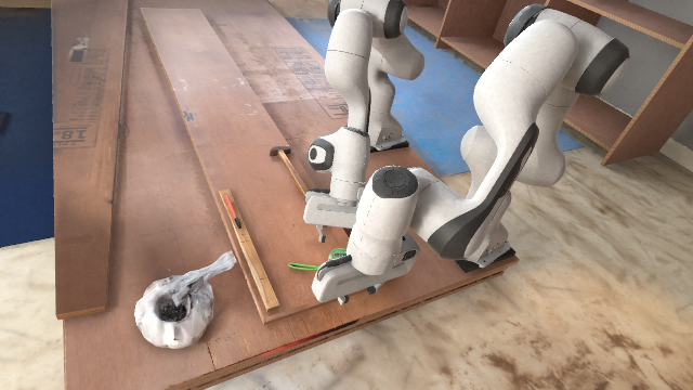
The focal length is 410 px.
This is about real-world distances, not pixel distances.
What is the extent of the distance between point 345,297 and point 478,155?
0.496 metres

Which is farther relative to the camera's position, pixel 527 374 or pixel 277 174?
pixel 277 174

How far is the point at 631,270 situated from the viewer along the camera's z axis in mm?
1459

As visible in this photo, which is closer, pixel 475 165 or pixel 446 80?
pixel 475 165

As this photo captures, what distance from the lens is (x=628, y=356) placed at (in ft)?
3.837

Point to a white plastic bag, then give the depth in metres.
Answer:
(175, 297), 0.894 metres

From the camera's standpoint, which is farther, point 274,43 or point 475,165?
point 274,43

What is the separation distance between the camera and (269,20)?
2466 mm

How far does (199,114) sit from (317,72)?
0.750 m

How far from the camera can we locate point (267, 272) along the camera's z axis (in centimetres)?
100.4

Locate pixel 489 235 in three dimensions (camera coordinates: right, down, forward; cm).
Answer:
(40.4, 11.4, 114.6)

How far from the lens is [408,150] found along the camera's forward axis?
5.343ft

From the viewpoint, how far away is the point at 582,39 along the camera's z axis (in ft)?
2.277

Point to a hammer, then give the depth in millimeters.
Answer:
(302, 186), 1241 millimeters

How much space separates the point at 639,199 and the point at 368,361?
1.556 meters

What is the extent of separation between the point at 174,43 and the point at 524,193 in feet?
5.580

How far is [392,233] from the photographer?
62.6cm

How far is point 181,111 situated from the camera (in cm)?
147.7

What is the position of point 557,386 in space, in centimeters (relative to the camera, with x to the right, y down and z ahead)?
(54.8, 49.7, 105.8)

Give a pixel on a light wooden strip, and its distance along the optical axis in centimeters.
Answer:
(248, 255), 101.8 centimeters

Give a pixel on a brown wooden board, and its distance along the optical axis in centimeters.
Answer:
[85, 38], 181.3 centimeters

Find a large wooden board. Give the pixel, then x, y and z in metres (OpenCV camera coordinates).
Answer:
[205,63], at (-0.621, -0.579, 1.789)
